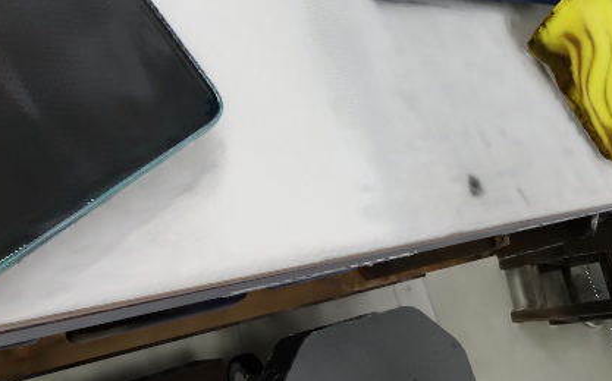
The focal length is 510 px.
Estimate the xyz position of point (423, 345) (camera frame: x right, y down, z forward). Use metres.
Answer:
(0.275, 0.364, 1.303)

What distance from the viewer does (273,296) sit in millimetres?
766

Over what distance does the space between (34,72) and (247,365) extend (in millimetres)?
1246

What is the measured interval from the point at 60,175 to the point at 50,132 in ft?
0.041

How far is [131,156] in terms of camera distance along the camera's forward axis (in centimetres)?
14.5

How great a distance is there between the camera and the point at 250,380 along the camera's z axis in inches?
49.10

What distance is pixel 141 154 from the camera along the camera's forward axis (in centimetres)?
14.7

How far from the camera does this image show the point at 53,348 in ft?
1.951

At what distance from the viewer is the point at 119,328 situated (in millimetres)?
555

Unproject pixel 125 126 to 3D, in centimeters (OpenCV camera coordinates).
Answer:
(-5.4, -1.9, 14.6)

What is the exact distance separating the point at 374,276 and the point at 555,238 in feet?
1.013

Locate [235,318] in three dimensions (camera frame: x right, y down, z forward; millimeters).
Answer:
(-101, 175, 725)

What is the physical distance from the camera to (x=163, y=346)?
134.5 centimetres

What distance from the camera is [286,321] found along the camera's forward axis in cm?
155.5

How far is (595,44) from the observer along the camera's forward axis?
298mm
